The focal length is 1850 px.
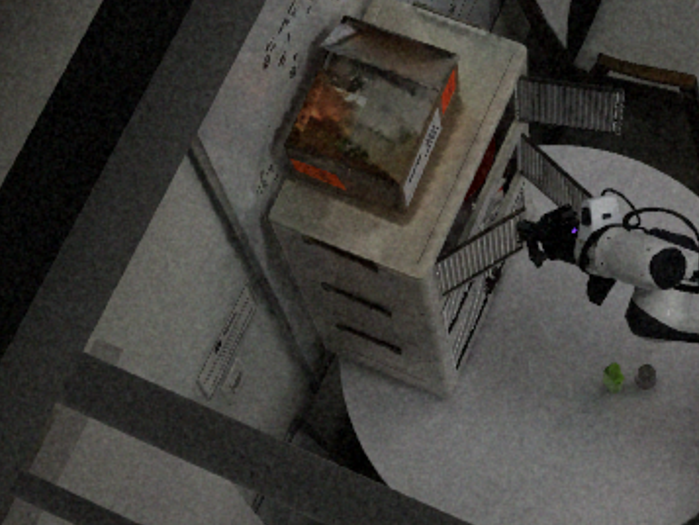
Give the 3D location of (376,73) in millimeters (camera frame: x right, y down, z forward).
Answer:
(46, -318, 3104)

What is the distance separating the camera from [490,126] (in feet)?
10.554

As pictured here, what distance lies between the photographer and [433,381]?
381.1 cm

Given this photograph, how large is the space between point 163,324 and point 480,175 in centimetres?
76.2

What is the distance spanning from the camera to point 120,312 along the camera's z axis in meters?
2.789

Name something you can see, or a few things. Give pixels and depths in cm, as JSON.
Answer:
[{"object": "cardboard box", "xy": [371, 85], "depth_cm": 309.9}]

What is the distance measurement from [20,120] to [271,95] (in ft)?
2.827

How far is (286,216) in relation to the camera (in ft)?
10.517

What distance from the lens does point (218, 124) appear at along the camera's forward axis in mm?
2835

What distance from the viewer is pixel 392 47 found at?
3.094m

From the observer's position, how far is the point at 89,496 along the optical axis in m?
2.478

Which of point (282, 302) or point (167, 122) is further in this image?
point (282, 302)

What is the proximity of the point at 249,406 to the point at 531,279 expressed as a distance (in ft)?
2.301

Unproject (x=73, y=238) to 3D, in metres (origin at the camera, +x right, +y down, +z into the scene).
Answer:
(-0.215, -0.019, 1.437)

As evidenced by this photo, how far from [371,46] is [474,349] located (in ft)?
3.417

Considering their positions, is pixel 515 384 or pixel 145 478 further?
pixel 515 384

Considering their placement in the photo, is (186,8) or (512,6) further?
(512,6)

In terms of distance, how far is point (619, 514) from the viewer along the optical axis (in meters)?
3.802
